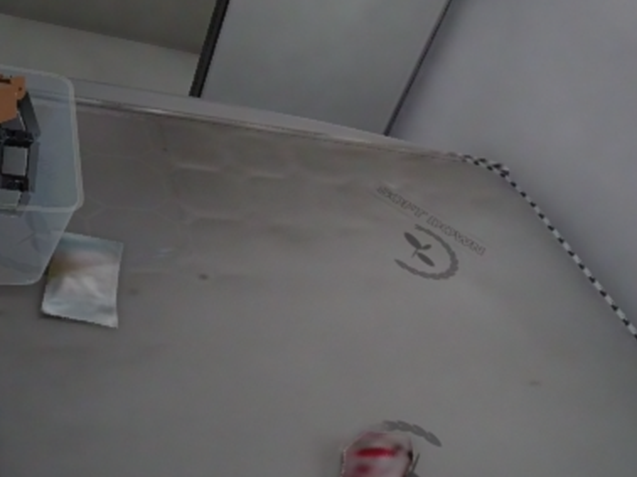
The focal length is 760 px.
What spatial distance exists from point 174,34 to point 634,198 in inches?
60.91

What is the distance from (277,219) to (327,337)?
10.11 inches

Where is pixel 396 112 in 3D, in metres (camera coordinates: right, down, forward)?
(0.226, -0.358, 2.141)

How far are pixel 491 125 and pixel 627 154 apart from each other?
448 mm

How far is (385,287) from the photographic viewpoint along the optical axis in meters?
1.198

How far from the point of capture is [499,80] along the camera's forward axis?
5.891ft

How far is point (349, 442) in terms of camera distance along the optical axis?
92.9 cm

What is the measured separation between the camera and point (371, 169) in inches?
58.27

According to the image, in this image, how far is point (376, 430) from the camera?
3.141ft

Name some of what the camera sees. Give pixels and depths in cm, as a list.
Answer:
- white sachet (69, 278): 98.1 cm

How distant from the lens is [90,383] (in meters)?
0.880

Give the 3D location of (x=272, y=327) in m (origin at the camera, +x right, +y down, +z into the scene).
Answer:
(-0.059, 0.121, 1.042)

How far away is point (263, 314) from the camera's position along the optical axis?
41.63 inches

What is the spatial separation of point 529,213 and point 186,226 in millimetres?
774

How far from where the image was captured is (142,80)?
87.69 inches
